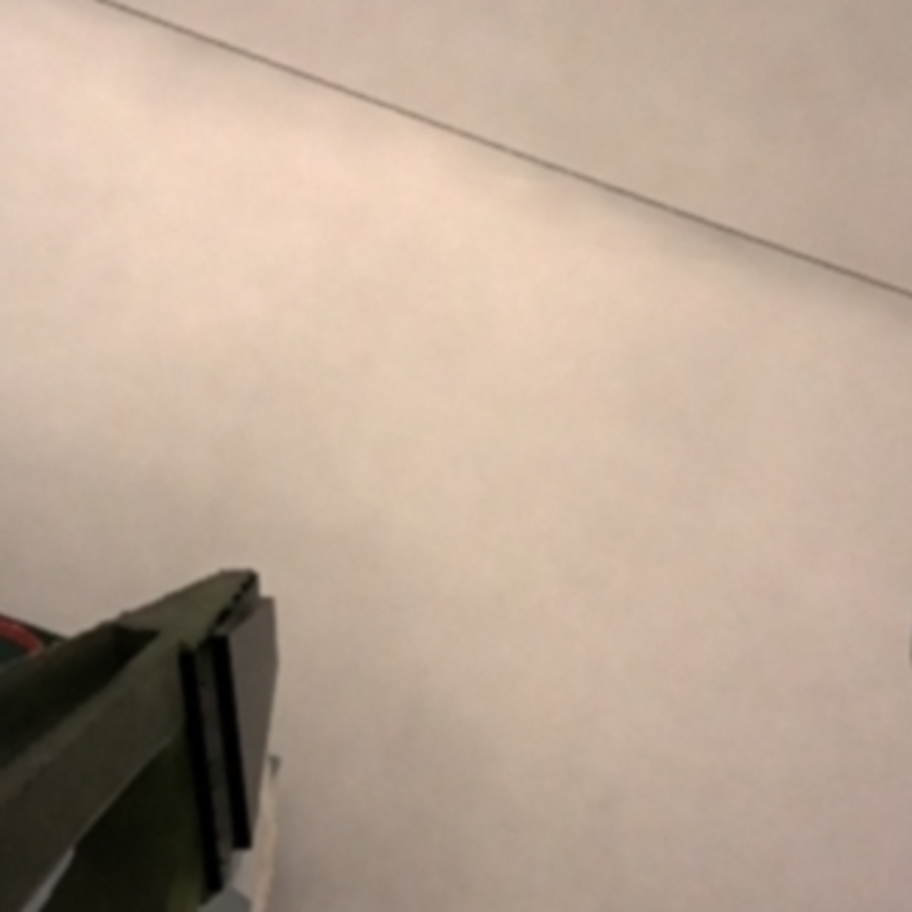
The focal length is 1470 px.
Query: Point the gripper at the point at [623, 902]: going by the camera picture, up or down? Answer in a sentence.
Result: I'd say down.
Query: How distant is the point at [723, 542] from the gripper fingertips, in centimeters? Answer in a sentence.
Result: It measures 37.9 cm.
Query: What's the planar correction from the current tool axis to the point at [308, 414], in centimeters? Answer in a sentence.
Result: Move 8.5 cm left and 14.3 cm down.
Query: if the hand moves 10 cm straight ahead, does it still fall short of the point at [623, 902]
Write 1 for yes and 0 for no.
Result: 1
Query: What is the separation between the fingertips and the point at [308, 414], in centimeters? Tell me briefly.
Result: 38.3 cm from the fingertips.
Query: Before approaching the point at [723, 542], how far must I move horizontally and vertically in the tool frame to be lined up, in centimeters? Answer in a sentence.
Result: Move the gripper 5.9 cm right and 18.1 cm down.
